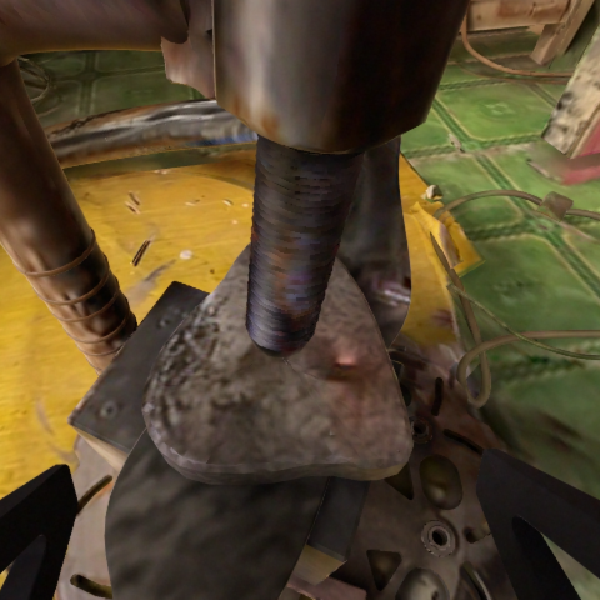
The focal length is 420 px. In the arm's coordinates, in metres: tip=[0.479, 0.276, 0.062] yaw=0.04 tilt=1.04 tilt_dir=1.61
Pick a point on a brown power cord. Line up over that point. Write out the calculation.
Brown power cord: at (551, 208)
Spot straight below the gripper: (276, 515)
Gap right in the image ~ 0.285 m
Gap up in the image ~ 0.287 m
Image right, in the arm's axes = (cos(yaw), sin(yaw)) = (cos(0.04), sin(0.04)) = (0.999, 0.040)
Image up, in the arm's axes = (-sin(yaw), cos(yaw)) = (-0.040, 0.999)
Move = gap right * image right + gap up * image up = 0.285 * (0.999, 0.040) + 0.287 * (-0.040, 0.999) = (0.273, 0.298) m
New position = tip + move = (0.479, 0.276) + (0.273, 0.298) = (0.752, 0.574) m
Length of the move = sqrt(0.273**2 + 0.298**2) = 0.404 m
Lined up to begin with (within 0.02 m)? 0.404 >= 0.02, so no
